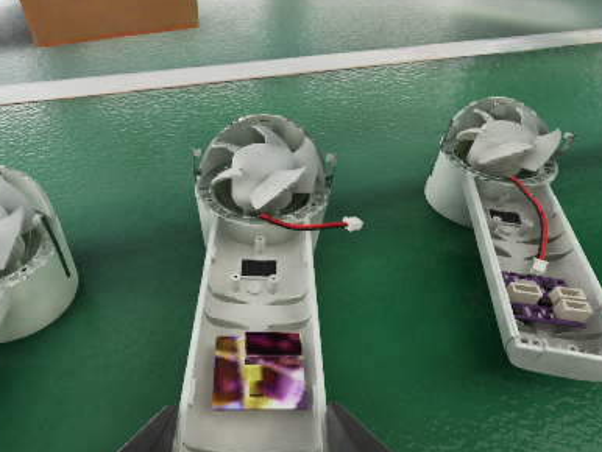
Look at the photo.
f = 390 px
How far from the camera would you say the white handheld fan located at x=284, y=200 is? Report lengths in centimeters. Round it.

I'd estimate 19 centimetres.

Between the white handheld fan located at x=284, y=200 and the purple circuit board located at x=529, y=300, what's the distance? Report lengths in centimeters. Round it.

They're about 11 centimetres apart.

i need the depth for the purple circuit board located at x=529, y=300
Report lengths in centimeters. Round it.

Approximately 17 centimetres.

Let me know the depth of the surface at x=162, y=328. Report lengths in centimeters. Round it.

About 17 centimetres.

camera to the surface at x=382, y=387 distance pls
Report lengths in centimeters. Round it.

The surface at x=382, y=387 sits about 16 centimetres away.

In this image, is the surface at x=579, y=236 over 36 centimetres away from the camera? Reply YES or NO.

NO.

What's the depth to the surface at x=367, y=45? Report lengths in centimeters. Round it.

Its depth is about 51 centimetres.

Tell me: the surface at x=409, y=119 or the surface at x=429, y=239, which is nearer the camera?

Should be the surface at x=429, y=239.

